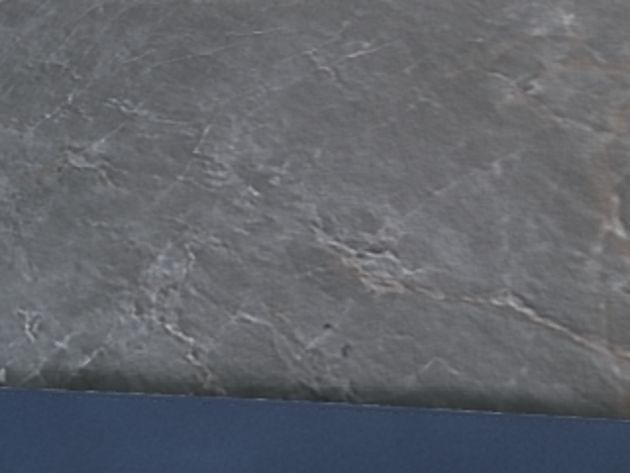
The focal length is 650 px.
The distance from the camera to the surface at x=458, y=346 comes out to 12.9 centimetres.
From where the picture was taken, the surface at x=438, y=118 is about 16.3 centimetres away.
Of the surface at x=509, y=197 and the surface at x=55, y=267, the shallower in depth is the surface at x=509, y=197.
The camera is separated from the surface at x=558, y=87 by 15.6 centimetres.
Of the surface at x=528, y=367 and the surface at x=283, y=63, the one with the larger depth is the surface at x=283, y=63.
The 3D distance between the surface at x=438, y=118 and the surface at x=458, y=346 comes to 6.2 centimetres.
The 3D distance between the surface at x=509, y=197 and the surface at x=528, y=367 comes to 4.2 centimetres.
